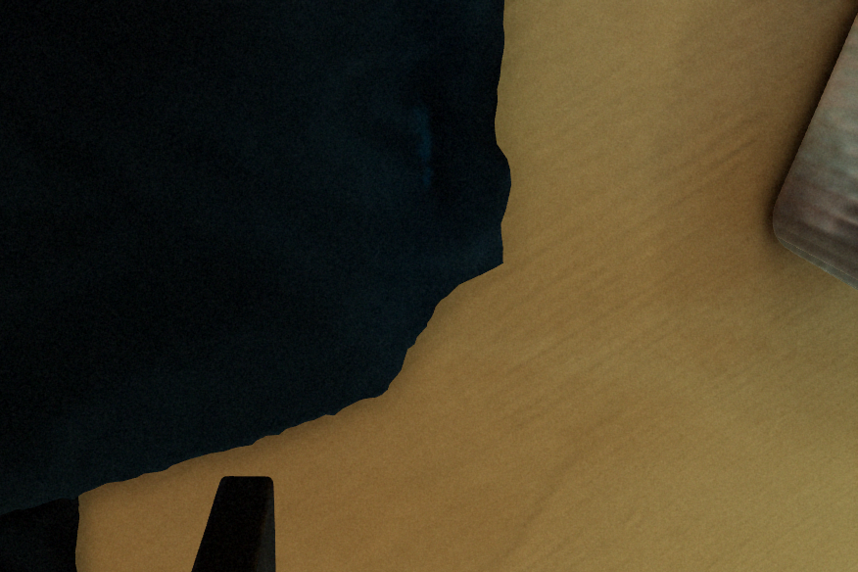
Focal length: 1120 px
- Is the closest approach of the TCP's axis to the point at x=278, y=405 within 3 cm? Answer in JSON.
- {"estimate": false}
- Lateral offset direction of the point at x=352, y=35 relative to the TCP: left or right? Answer in JSON.
- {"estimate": "left"}
- Where does the point at x=12, y=119 sit laterally compared with the fingertips? Answer in centimeters. Answer in JSON. Count left as positive.
- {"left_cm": 11.5}
- vertical distance from gripper axis to the point at x=12, y=119 (end-effector frame)? Answer in centimeters. Answer in JSON. Count down as positive.
- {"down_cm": -4.7}
